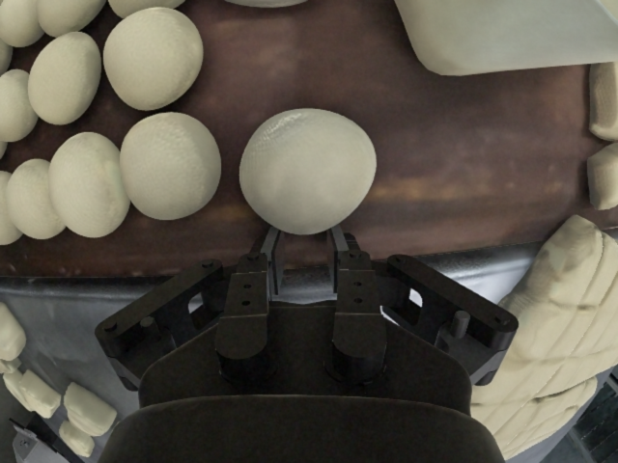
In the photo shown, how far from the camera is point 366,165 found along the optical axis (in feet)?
0.412

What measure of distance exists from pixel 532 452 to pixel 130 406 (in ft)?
2.424

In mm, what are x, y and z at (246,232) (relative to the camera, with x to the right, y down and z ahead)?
(-37, 1, 164)

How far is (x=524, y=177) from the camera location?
154 mm

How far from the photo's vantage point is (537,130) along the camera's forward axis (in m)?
0.143

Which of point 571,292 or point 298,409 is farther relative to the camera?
point 571,292

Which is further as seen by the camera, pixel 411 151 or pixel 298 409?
pixel 411 151

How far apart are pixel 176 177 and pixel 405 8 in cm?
13.4

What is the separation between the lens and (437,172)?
15.3 centimetres

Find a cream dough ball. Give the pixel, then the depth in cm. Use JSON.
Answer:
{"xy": [334, 175], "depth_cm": 11.7}

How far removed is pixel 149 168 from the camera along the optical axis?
0.109 metres

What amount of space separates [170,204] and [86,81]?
10.0 cm

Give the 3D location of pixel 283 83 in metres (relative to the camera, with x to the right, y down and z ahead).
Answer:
(-0.014, -0.080, 0.137)

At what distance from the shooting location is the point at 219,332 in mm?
60

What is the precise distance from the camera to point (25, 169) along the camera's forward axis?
0.112m

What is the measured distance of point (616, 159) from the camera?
0.117m

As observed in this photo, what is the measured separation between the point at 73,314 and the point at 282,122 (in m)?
0.242

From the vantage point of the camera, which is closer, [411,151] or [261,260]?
[261,260]
